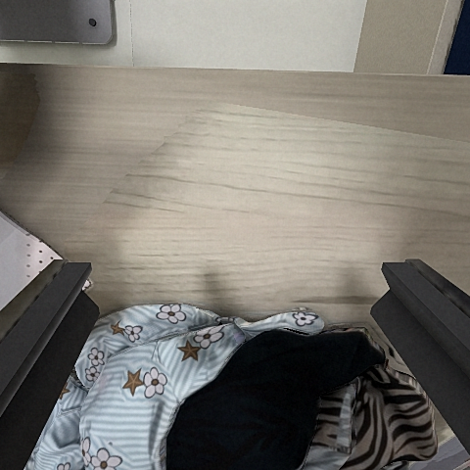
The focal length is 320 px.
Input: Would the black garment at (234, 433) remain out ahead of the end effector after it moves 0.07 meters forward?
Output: No
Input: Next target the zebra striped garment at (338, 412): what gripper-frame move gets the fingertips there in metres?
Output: Right 0.090 meters / down 0.167 meters / forward 0.060 meters
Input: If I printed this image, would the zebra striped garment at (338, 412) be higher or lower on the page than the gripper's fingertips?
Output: Lower
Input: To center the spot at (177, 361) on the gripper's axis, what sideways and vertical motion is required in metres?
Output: Left 0.032 meters / down 0.120 meters
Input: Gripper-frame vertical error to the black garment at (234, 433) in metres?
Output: Down 0.164 meters
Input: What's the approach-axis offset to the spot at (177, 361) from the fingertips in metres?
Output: 0.066 meters
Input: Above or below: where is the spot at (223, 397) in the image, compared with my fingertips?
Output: Below
